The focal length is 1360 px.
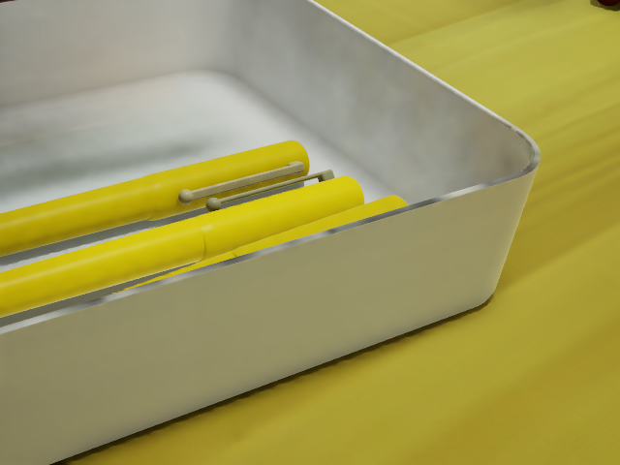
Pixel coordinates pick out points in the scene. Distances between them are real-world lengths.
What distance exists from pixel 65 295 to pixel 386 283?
0.295 feet

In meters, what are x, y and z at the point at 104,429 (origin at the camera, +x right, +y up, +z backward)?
(-0.051, -0.049, -0.334)

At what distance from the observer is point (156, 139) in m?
0.476

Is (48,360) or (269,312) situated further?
(269,312)

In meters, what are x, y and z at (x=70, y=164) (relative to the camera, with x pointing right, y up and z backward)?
(-0.080, 0.023, -0.454)

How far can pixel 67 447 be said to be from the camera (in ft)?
1.079

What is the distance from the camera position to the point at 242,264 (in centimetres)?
33.1

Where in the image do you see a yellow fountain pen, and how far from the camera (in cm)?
(68, 226), 40.5 cm

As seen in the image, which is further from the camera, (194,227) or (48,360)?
(194,227)

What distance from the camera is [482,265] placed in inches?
15.74

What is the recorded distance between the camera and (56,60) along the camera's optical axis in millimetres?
483

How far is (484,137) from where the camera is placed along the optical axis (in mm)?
421

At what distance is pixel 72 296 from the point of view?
0.383 metres

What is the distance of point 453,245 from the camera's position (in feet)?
1.260

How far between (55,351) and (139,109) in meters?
0.200

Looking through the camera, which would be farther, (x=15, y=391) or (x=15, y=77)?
(x=15, y=77)

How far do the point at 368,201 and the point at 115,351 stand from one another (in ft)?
0.514
